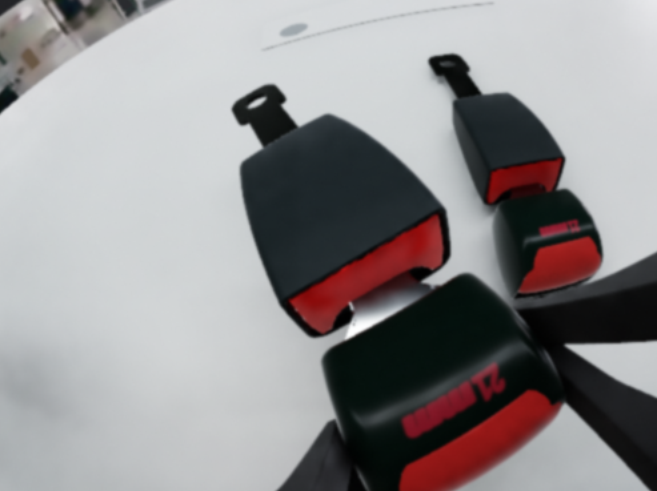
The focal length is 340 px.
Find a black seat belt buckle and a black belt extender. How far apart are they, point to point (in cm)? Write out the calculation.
Black seat belt buckle: at (347, 190), depth ~ 9.0 cm
Black belt extender: at (412, 361), depth ~ 6.2 cm
Difference in the image plane ~ 3.8 cm
Depth difference = 9.0 - 6.2 = 2.8 cm
Total distance = sqrt(difference in the image plane**2 + depth difference**2) = sqrt(3.8**2 + 2.8**2) = 4.7 cm
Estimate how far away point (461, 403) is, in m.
0.052
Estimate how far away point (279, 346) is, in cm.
16.3
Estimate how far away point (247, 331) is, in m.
0.174
